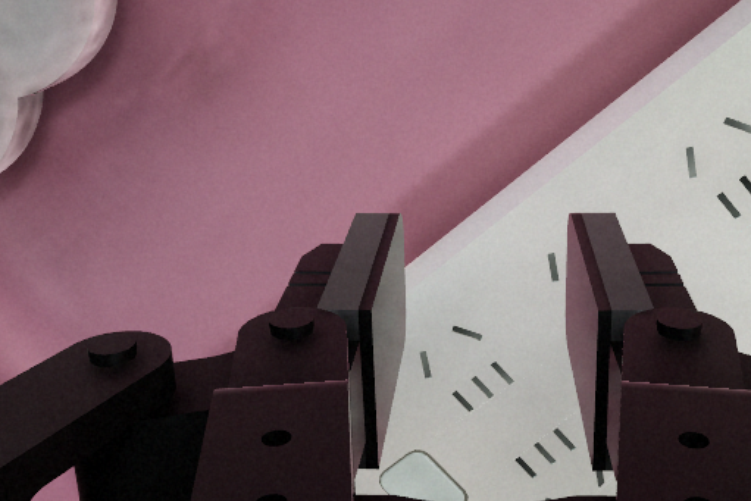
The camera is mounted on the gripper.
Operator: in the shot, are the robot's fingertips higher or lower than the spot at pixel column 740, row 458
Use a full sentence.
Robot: In the shot, the robot's fingertips appear higher than the spot at pixel column 740, row 458.
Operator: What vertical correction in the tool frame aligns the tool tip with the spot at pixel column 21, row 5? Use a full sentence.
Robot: Measured in the wrist cam image, the spot at pixel column 21, row 5's vertical distance from the end effector's aim line is 2.4 centimeters up.
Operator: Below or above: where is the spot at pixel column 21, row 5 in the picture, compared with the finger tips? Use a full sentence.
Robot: In the picture, the spot at pixel column 21, row 5 is above the finger tips.
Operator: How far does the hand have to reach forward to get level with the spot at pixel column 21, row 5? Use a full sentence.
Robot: The gripper's remaining advance to be level with the spot at pixel column 21, row 5 is 11.8 centimeters.
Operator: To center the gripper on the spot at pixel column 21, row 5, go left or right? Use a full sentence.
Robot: Aligning the TCP with the spot at pixel column 21, row 5 requires a shift to the left.
